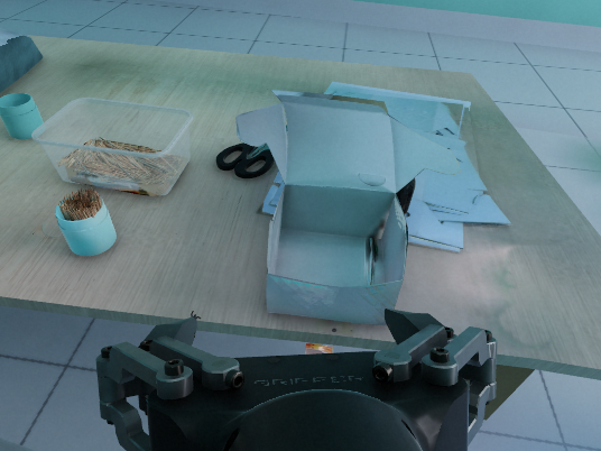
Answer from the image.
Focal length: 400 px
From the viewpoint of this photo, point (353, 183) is forty-five centimetres away.
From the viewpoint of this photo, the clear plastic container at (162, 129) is fifty-seven centimetres away.
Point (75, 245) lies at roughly forty-three centimetres from the camera.
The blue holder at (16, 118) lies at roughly fifty-eight centimetres from the camera.
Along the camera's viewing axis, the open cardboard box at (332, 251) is forty-seven centimetres out.
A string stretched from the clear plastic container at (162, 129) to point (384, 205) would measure thirty-four centimetres.
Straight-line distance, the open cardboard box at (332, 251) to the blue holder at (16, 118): fifty-one centimetres.
